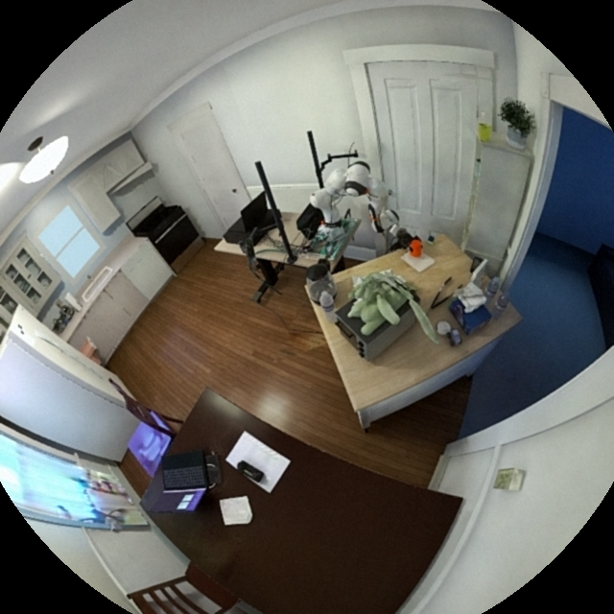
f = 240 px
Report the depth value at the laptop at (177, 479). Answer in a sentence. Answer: The laptop at (177, 479) sits about 100.0 centimetres away.
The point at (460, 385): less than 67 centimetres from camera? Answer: No
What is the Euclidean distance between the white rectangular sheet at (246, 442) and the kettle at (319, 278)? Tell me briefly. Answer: About 92.3 centimetres apart.
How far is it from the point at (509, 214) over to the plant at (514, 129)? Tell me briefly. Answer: About 52.6 centimetres apart.
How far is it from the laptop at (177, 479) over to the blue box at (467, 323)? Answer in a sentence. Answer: That's roughly 174.4 centimetres.
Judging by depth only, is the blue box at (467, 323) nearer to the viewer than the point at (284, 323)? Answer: Yes
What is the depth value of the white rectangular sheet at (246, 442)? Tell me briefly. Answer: 110.0 centimetres from the camera.
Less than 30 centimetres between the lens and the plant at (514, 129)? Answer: No
